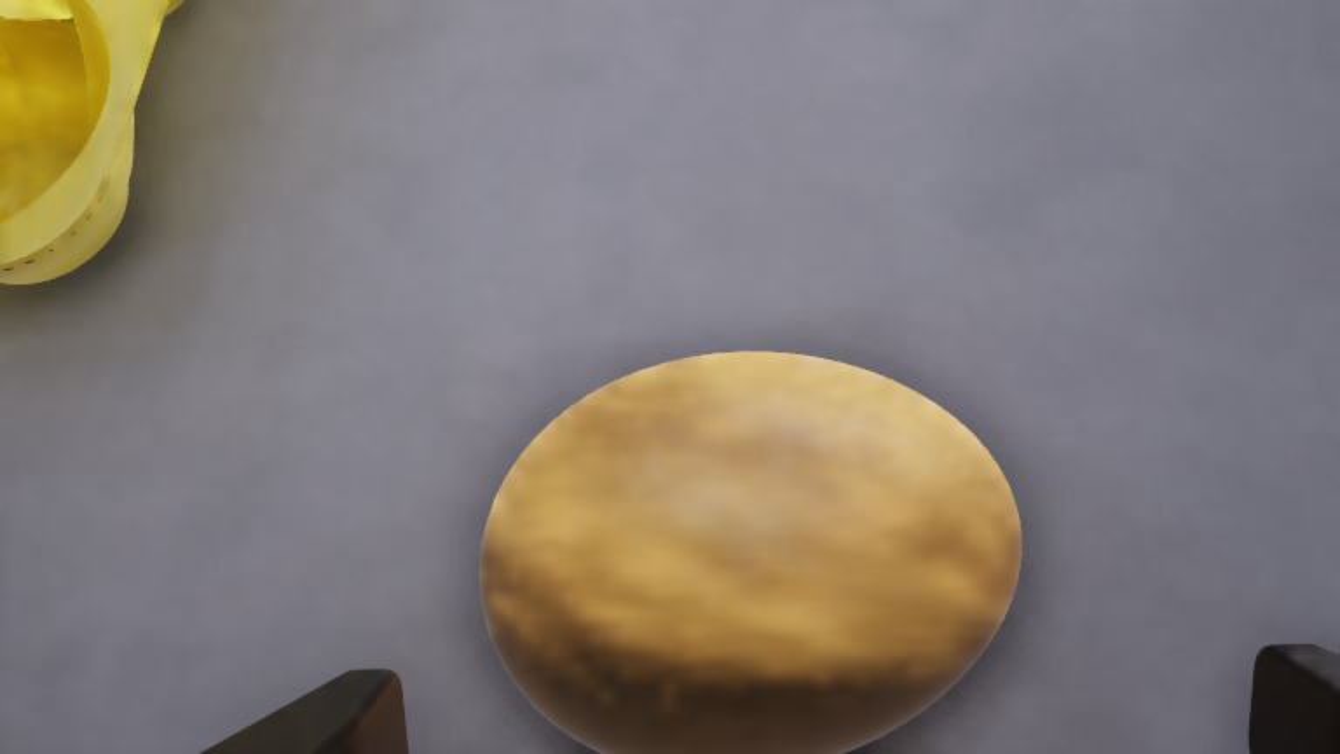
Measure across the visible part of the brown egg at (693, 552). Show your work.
Physical size ≈ 5.3 cm
Edges: (480, 552), (1022, 552)
Size in the image = 1022 - 480 = 542 px
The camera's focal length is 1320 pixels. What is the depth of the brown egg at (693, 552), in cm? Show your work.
Distance = focal length · physical size / size in the image = 1320 · 5.3 / 542 = 12.9 cm
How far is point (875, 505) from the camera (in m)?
0.121
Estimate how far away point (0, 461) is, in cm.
17.7
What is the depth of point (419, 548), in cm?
16.6
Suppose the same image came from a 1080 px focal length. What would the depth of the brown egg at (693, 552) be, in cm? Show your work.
Distance = focal length · physical size / size in the image = 1080 · 5.3 / 542 = 10.6 cm
